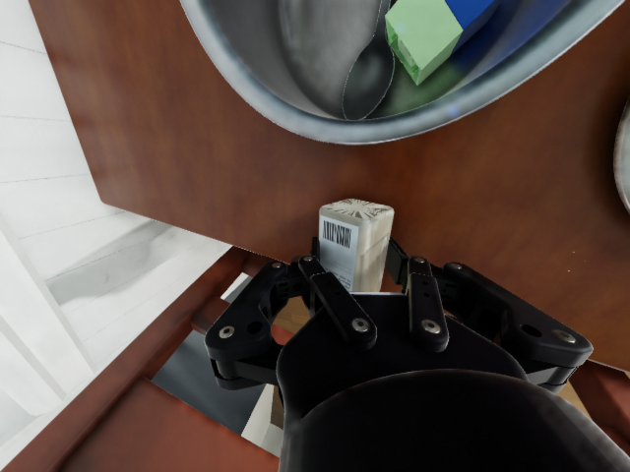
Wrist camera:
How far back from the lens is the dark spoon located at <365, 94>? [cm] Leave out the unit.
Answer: 13.2
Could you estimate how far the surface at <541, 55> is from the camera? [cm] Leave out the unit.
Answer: 5.6
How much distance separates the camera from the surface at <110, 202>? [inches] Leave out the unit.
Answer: 11.1
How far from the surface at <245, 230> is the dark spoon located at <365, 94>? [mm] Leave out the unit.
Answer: 171
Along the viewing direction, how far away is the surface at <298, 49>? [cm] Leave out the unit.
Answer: 13.6
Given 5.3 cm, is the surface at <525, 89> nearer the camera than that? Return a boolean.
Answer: False
